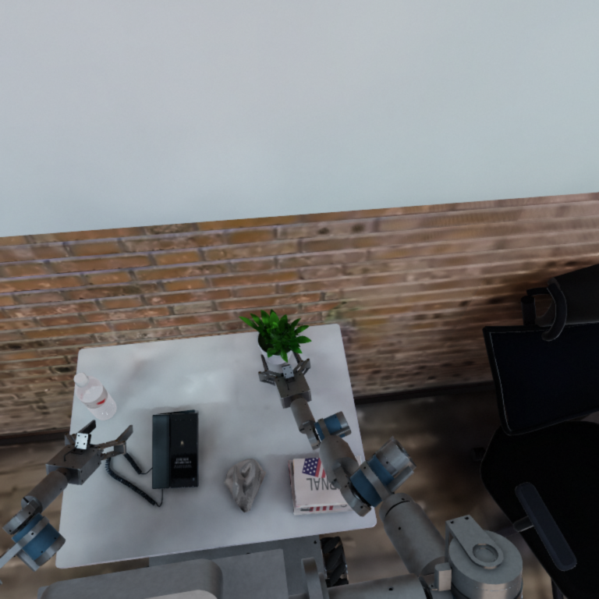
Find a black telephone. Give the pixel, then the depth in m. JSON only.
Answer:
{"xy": [186, 441], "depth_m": 1.380}

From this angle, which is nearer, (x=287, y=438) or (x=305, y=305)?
(x=287, y=438)

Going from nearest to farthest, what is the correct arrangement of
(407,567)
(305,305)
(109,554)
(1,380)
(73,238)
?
(407,567), (73,238), (109,554), (305,305), (1,380)

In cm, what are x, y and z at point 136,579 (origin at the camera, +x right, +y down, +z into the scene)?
(-13.6, 23.5, 43.6)

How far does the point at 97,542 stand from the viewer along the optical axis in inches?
51.61

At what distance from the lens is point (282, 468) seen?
1.421 meters

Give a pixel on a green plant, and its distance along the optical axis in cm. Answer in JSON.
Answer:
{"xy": [284, 340], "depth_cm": 145.2}

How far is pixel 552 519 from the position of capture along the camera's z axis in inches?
59.05

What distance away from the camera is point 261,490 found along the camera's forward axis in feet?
4.553

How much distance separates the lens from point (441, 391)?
2315 mm

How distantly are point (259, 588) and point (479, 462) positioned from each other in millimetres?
1845

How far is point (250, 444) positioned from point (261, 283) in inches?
17.69

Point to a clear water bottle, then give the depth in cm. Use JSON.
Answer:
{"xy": [104, 409], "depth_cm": 141.7}

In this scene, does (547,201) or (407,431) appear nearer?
(547,201)

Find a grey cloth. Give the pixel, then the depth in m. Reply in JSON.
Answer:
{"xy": [246, 473], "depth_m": 1.381}

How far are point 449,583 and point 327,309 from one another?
1.031 m

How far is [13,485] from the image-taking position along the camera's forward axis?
2098 millimetres

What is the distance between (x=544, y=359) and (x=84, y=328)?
1.390m

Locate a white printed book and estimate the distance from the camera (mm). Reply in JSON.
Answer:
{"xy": [299, 511], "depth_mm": 1331}

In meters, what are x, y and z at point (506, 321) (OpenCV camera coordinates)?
(0.730, 0.078, 1.837)

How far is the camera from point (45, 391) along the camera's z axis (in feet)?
6.019

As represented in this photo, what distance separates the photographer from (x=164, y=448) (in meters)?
1.375
